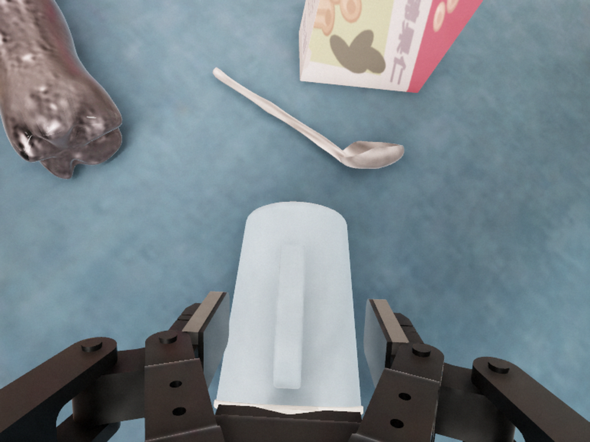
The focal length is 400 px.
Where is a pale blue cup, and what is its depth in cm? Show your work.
Location: (309, 274)
Opposite edges: (288, 405), (295, 201)
Size in pixels = √((295 − 288)² + (405 − 201)²) = 204 px
Physical size ≈ 10.6 cm
Distance from the camera = focal length × physical size / size in pixels = 400 × 10.6 / 204 = 20.8 cm
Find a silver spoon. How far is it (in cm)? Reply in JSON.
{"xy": [379, 152], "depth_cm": 28.6}
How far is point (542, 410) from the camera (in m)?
0.09
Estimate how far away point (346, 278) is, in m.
0.23
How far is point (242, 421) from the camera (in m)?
0.08
